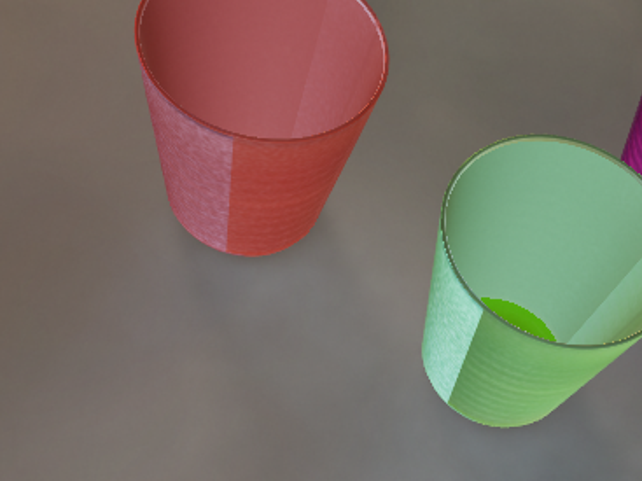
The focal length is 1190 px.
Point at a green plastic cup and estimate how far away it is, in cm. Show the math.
Pixel: (523, 233)
Edge pixels: (536, 421), (576, 140)
Apparent span = √((576 − 536)² + (421 − 140)²) = 284 px
Real span ≈ 9.2 cm
Distance from the camera = focal length × real span / apparent span = 1190 × 9.2 / 284 = 38.5 cm
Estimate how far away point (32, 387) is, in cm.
37.5
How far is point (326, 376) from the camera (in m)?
0.40
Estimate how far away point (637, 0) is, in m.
0.53
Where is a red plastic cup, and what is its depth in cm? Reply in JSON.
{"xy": [268, 67], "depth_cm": 40.9}
